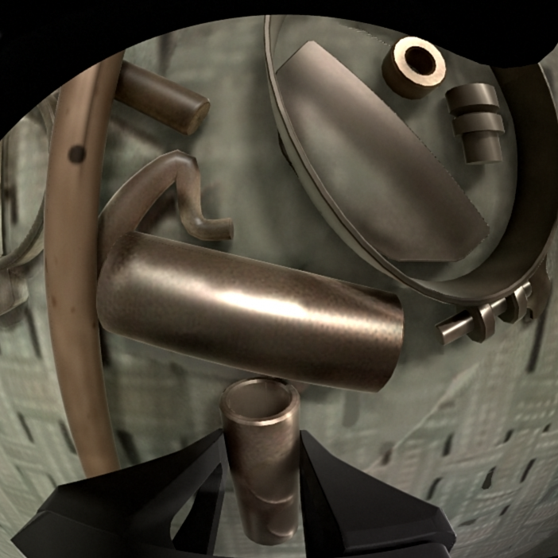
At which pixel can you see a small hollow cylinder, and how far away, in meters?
(413, 49), 0.087 meters

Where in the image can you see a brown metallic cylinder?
(243, 323)

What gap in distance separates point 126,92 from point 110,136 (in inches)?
0.95

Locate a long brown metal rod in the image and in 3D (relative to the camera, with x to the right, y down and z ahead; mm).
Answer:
(62, 233), at (-68, -14, 82)

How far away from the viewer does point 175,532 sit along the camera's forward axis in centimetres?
15.4

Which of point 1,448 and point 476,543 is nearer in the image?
point 1,448

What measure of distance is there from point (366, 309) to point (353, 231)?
27 millimetres

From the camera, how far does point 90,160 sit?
8.2cm

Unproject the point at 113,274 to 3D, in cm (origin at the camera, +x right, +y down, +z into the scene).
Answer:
(-5.3, -0.1, 9.1)

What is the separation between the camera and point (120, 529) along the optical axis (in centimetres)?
3.5

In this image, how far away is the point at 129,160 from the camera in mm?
110

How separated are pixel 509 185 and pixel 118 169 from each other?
166 millimetres

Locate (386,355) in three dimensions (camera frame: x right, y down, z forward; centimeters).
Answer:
(3.4, 2.5, 9.4)

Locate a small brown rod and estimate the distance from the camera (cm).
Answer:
(182, 113), 9.1 cm

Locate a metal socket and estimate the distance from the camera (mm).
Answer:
(256, 401), 115 mm

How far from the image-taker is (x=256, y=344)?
9.3cm

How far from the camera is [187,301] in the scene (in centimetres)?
9.2

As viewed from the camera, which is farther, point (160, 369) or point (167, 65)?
point (160, 369)

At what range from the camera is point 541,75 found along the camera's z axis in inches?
2.84

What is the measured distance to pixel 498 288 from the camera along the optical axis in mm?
93

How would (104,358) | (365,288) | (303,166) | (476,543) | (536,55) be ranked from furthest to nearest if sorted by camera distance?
(476,543)
(104,358)
(365,288)
(303,166)
(536,55)

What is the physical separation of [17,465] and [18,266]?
15.0 centimetres
